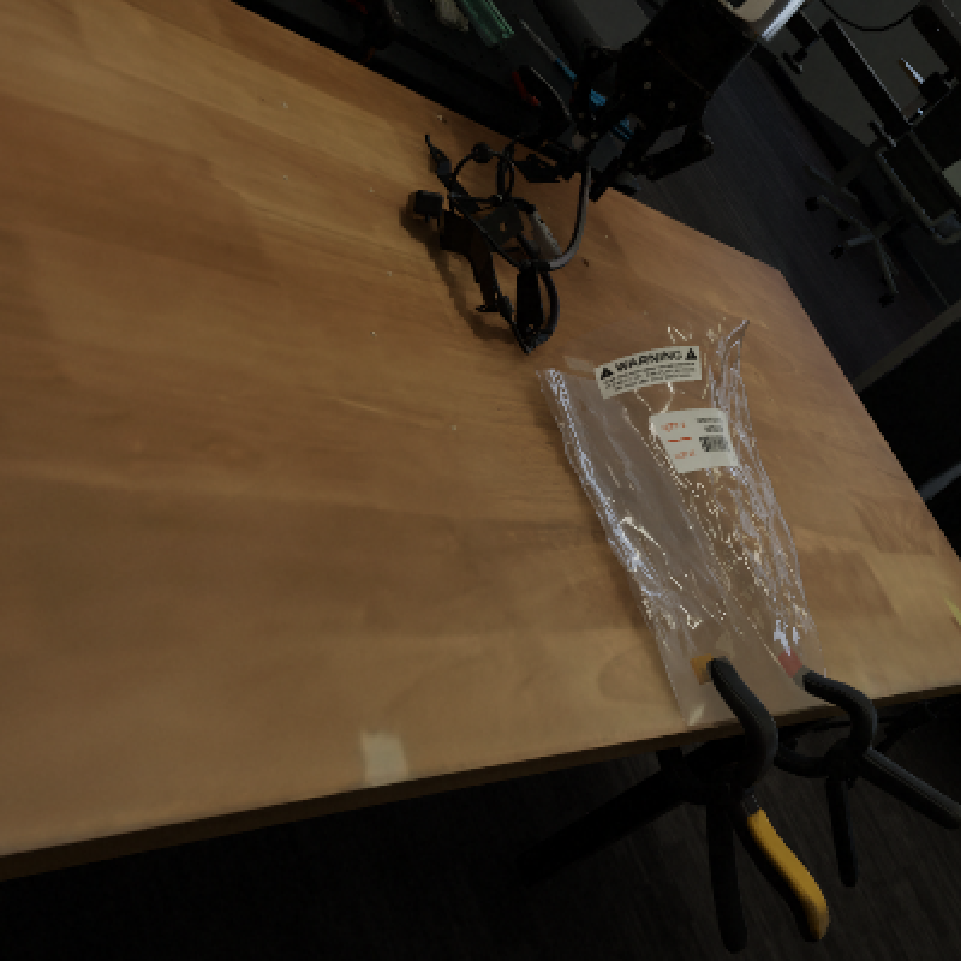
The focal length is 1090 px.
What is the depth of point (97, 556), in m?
0.447
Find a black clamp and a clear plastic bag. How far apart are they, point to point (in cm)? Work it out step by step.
Black clamp: at (832, 765), depth ~ 80.0 cm
Clear plastic bag: at (729, 536), depth ~ 73.8 cm
Gap in the image plane ~ 19.1 cm
Depth gap = 80.0 - 73.8 = 6.2 cm
Total distance = sqrt(gap in the image plane**2 + depth gap**2) = sqrt(19.1**2 + 6.2**2) = 20.1 cm
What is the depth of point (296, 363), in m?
0.614
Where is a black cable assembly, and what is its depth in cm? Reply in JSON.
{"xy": [476, 251], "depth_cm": 78.0}
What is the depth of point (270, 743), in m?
0.454
